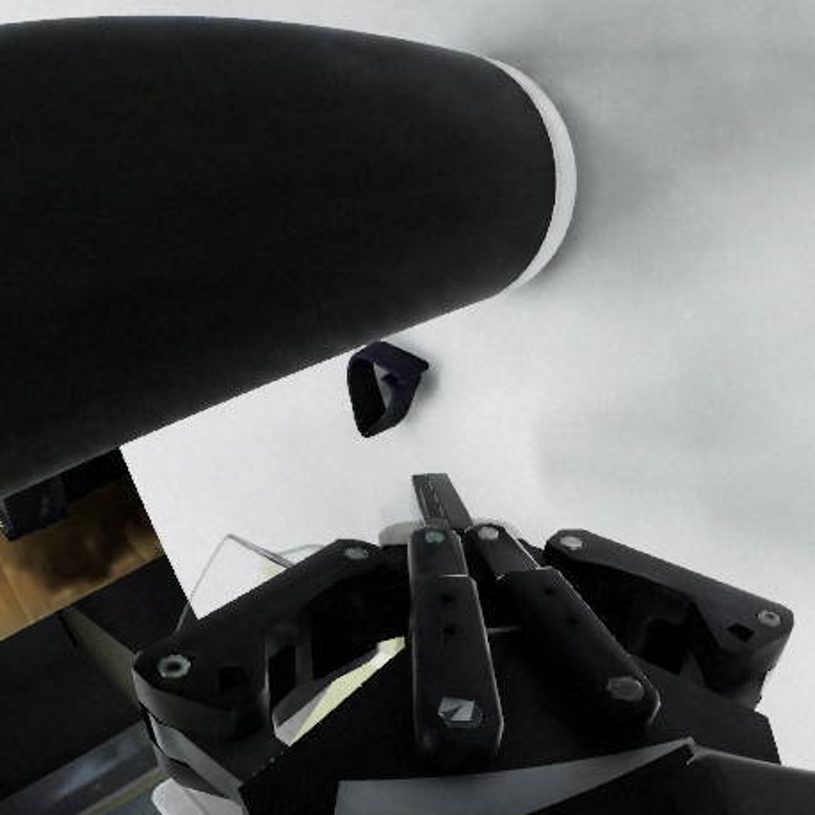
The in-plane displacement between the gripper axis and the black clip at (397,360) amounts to 1 cm to the left and 4 cm up.
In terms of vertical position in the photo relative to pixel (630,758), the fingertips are further up.
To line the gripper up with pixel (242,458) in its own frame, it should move 8 cm to the left and 4 cm down.
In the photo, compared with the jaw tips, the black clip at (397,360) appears higher.
